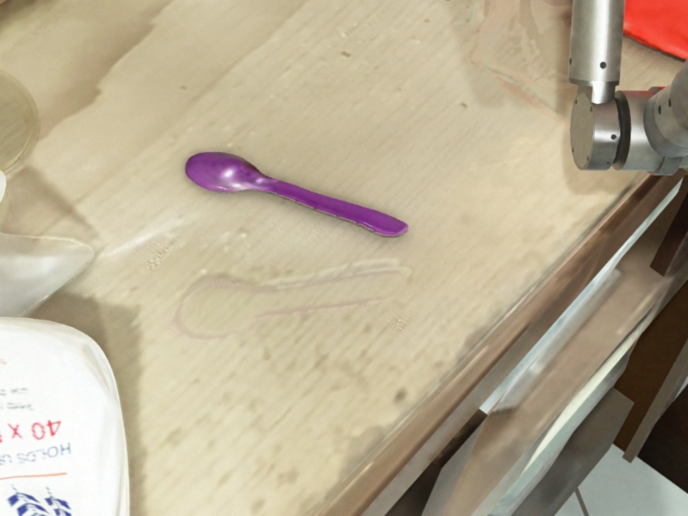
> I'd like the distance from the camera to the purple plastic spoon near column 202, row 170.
The distance from the camera to the purple plastic spoon near column 202, row 170 is 1.87 m.
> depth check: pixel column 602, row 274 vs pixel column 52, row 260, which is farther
Of the two, pixel column 602, row 274 and pixel column 52, row 260, the farther is pixel column 602, row 274.
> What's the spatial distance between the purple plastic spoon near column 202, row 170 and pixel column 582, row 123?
The vector from the purple plastic spoon near column 202, row 170 to pixel column 582, row 123 has a length of 0.30 m.
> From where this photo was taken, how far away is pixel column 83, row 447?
The distance between the camera and pixel column 83, row 447 comes out to 1.62 m.
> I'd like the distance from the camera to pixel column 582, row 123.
The depth of pixel column 582, row 123 is 1.78 m.
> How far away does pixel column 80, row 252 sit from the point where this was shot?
Seen from the camera, pixel column 80, row 252 lies at a depth of 1.81 m.
